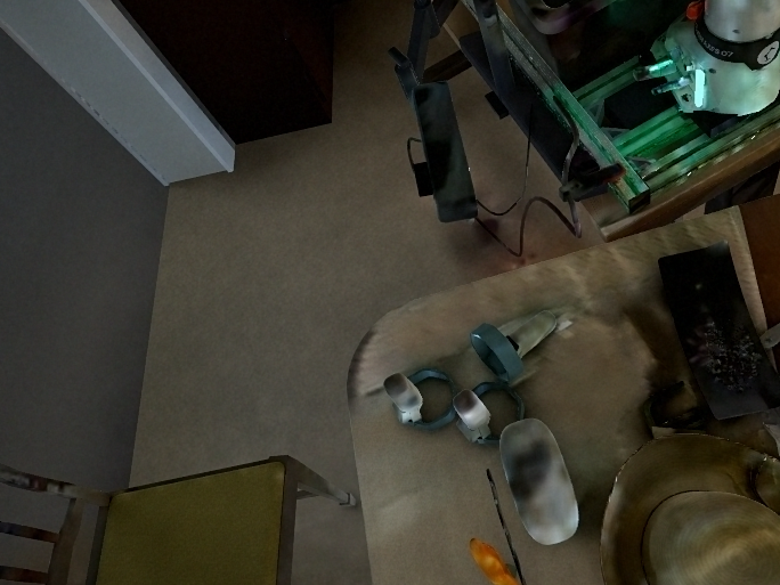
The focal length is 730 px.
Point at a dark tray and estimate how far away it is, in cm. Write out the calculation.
Pixel: (713, 358)
Opposite edges: (687, 252), (754, 412)
Span in the image = sqrt((754 - 687)^2 + (412 - 252)^2) = 173 px
True span ≈ 25.6 cm
Distance from the camera = focal length * true span / span in the image = 730 * 25.6 / 173 = 108.0 cm
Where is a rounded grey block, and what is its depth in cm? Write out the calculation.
Pixel: (539, 480)
Opposite edges: (519, 420), (559, 542)
Span in the image = sqrt((559 - 519)^2 + (542 - 420)^2) = 128 px
True span ≈ 16.4 cm
Distance from the camera = focal length * true span / span in the image = 730 * 16.4 / 128 = 93.5 cm
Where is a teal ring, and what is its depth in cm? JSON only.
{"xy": [500, 348], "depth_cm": 102.5}
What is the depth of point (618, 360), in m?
1.07
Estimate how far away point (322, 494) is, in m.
1.73
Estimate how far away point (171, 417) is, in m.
2.16
